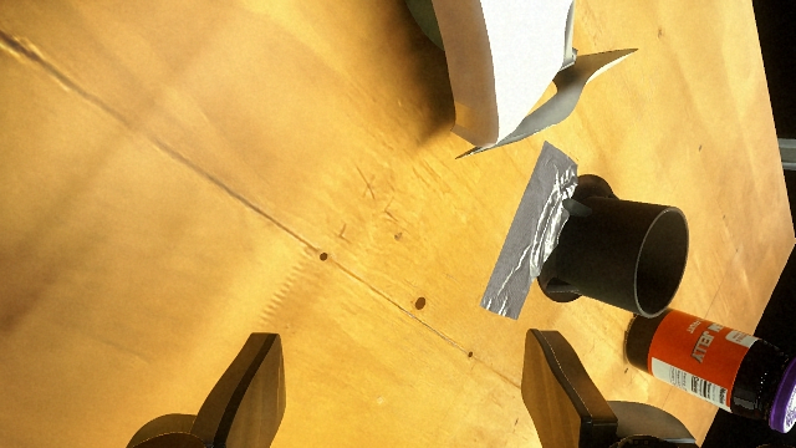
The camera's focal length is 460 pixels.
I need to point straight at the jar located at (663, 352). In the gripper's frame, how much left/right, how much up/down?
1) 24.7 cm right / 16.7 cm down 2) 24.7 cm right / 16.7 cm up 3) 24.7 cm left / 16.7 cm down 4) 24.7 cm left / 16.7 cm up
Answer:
1
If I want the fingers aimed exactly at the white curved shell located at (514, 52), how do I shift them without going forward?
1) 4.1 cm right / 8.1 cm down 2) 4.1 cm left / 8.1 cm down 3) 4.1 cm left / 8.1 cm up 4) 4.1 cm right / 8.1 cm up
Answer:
4
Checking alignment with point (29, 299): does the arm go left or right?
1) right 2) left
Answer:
2
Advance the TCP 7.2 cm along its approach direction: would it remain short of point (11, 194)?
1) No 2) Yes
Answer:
1
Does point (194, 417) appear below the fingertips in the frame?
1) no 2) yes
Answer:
2
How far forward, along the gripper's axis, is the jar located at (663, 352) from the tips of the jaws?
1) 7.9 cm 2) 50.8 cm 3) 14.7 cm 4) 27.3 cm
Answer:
4
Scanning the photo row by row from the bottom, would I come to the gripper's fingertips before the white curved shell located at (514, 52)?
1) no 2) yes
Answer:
2
